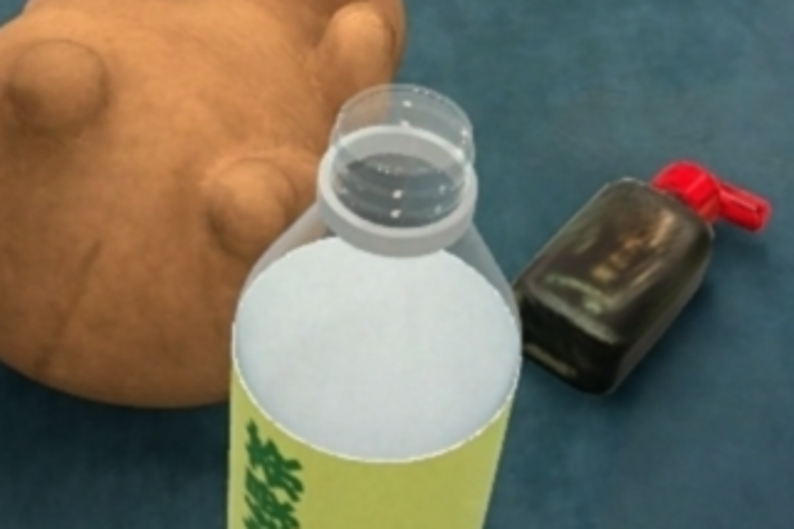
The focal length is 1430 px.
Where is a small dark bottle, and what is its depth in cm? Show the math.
Location: (627, 250)
Opposite edges: (575, 215), (680, 310)
Size in the image = sqrt((680 - 575)^2 + (310 - 215)^2) = 142 px
Real size ≈ 4.9 cm
Depth = focal length * real size / size in the image = 1430 * 4.9 / 142 = 49.3 cm
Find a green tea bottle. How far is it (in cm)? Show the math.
Location: (384, 374)
Opposite edges: (232, 345), (521, 351)
Size in the image = sqrt((521 - 232)^2 + (351 - 345)^2) = 289 px
Real size ≈ 5.9 cm
Depth = focal length * real size / size in the image = 1430 * 5.9 / 289 = 29.2 cm
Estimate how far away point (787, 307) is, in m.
0.527
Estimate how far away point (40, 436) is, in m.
0.456
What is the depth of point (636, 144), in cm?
58.5
